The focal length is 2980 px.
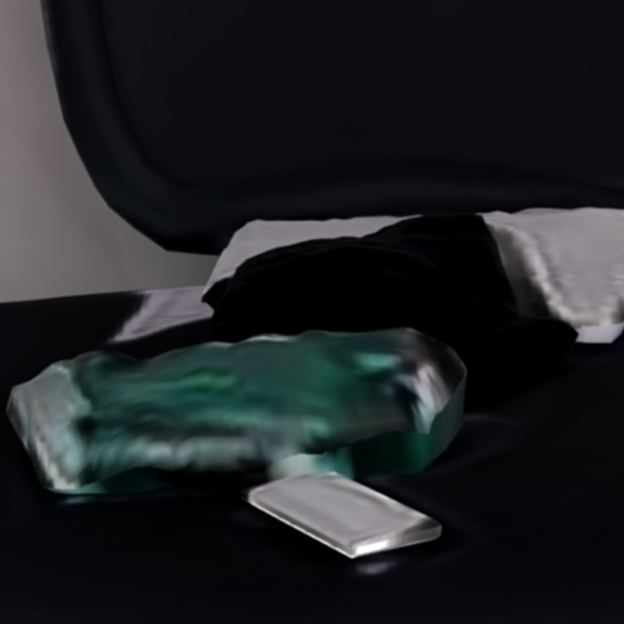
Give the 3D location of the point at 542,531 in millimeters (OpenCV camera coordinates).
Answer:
(95, 90, 1230)

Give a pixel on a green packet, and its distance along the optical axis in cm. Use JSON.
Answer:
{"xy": [312, 375], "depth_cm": 128.2}

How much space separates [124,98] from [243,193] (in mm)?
87

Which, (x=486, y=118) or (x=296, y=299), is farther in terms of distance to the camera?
(x=486, y=118)

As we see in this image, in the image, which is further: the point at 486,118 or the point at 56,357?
the point at 486,118

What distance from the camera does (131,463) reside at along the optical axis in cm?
128.0

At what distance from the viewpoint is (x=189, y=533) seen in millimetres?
1246

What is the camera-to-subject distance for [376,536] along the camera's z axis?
3.974ft

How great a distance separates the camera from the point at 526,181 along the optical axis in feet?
5.272

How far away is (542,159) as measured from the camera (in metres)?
1.610

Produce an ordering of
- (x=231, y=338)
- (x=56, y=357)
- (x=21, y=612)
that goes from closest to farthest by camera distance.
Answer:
(x=21, y=612) < (x=231, y=338) < (x=56, y=357)

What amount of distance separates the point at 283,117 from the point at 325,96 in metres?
0.026

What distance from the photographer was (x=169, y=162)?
5.435 ft

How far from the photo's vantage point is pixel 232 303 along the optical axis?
1.403 metres

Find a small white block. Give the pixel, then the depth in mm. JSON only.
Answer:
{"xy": [357, 522], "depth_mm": 1226}

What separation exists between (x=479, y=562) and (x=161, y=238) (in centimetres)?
49.0

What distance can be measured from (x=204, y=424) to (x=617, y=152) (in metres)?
0.403

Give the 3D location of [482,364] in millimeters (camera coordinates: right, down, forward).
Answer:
(78, 24, 1363)

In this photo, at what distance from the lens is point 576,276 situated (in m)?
1.490
